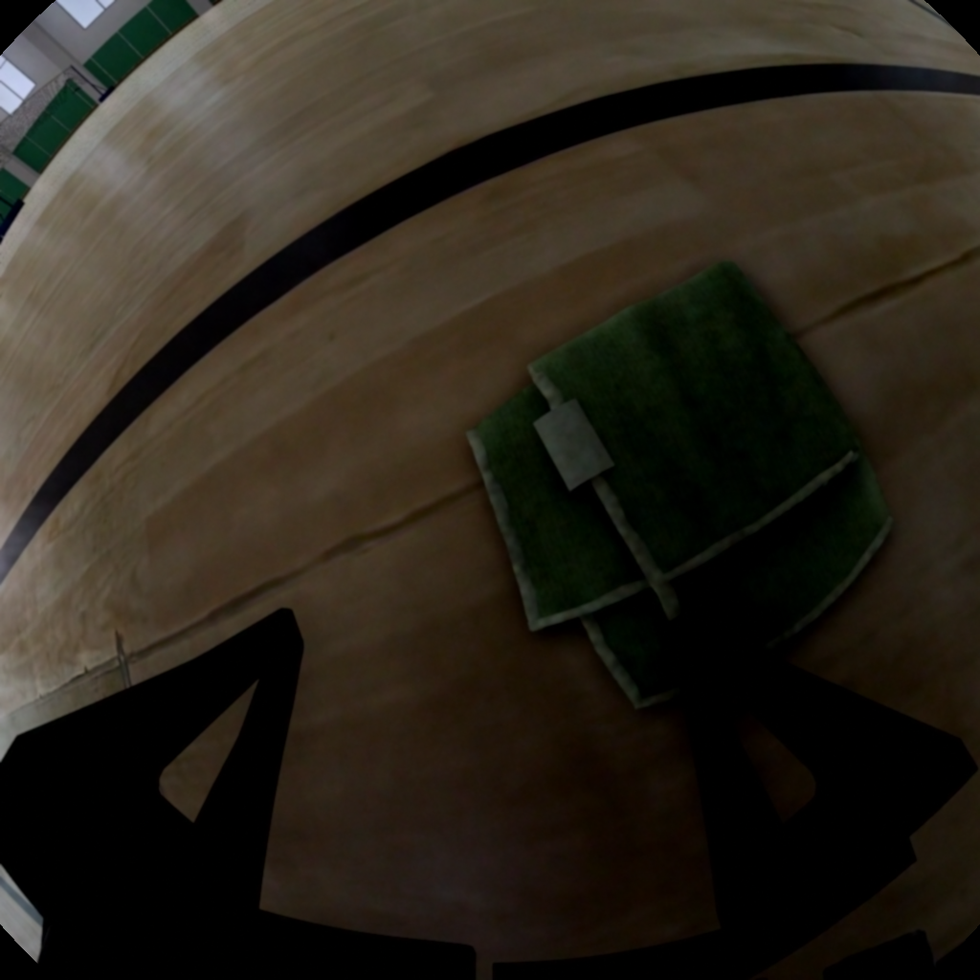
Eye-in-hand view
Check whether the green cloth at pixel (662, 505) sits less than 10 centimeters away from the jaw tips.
yep

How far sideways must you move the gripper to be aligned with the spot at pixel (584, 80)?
5.4 centimeters right

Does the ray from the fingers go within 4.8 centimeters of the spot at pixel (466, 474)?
yep

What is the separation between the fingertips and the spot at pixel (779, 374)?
approximately 11.3 centimeters

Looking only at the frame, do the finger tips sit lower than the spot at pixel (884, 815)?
nope

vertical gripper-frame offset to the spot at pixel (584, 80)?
20.7 centimeters up

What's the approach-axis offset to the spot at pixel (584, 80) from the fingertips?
approximately 19.0 centimeters

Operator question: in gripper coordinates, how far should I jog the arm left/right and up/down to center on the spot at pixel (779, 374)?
8.8 centimeters right, then 5.9 centimeters up

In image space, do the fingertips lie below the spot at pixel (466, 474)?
yep

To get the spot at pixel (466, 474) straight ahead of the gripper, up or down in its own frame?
up

